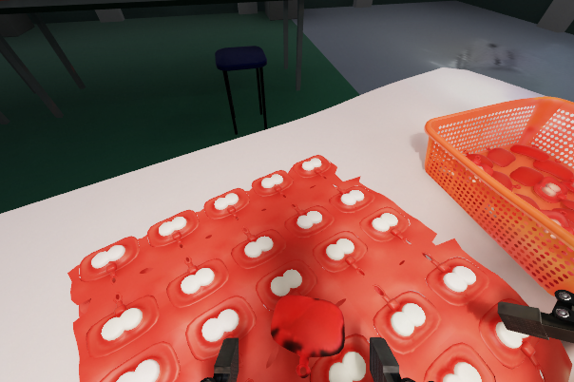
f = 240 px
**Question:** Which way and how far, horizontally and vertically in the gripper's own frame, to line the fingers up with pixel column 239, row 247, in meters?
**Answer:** 0.06 meters left; 0.02 meters up

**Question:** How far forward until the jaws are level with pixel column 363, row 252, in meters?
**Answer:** About 0.10 meters

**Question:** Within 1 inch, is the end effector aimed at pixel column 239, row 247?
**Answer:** No

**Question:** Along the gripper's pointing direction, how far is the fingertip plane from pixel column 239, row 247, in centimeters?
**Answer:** About 11 centimeters

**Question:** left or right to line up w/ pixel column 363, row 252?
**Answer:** Right

